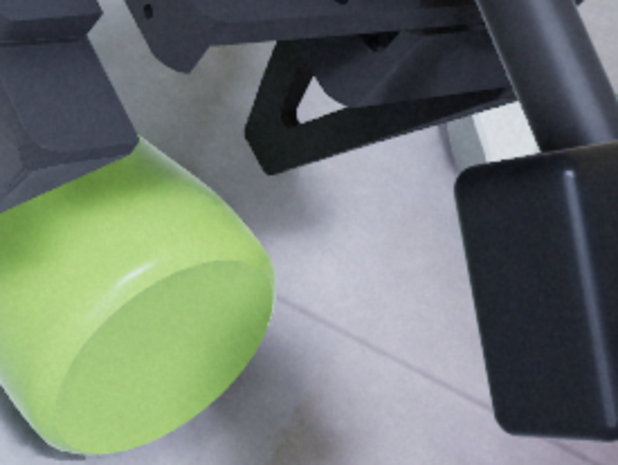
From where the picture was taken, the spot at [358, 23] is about 8.1 in away.
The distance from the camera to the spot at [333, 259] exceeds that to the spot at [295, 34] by 7.6 in.
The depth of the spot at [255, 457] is 13.2 in.
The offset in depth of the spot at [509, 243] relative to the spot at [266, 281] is -4.6 in.
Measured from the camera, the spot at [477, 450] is 14.2 in away.
